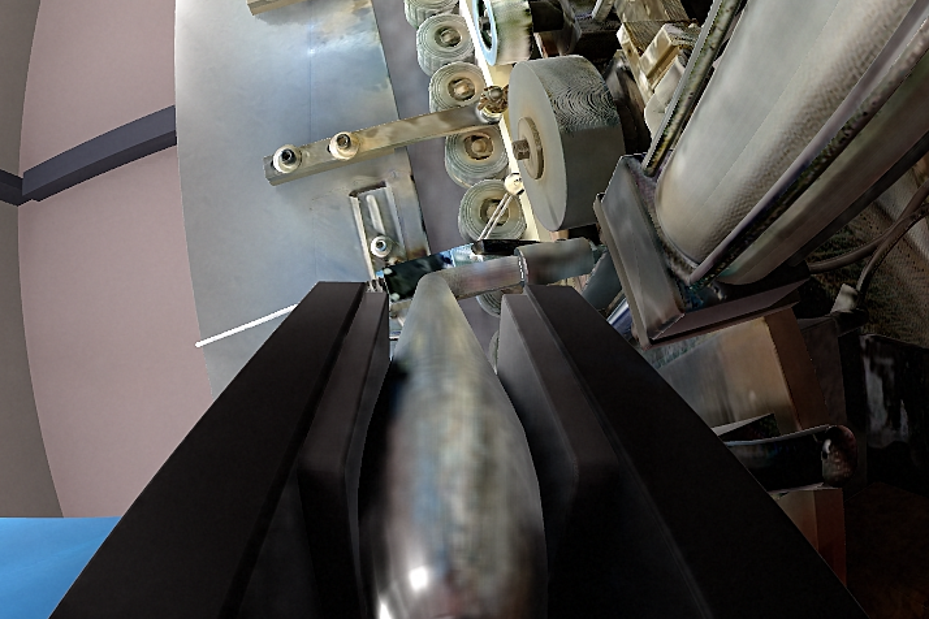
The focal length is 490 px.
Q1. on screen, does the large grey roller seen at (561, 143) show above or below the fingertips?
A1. Above.

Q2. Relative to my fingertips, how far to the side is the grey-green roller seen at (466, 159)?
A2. Right 1.2 inches.

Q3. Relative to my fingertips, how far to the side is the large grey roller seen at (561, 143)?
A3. Right 2.9 inches.

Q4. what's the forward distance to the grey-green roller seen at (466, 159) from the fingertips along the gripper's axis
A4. Roughly 15.0 inches.

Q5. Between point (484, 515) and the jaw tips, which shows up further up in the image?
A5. The jaw tips.

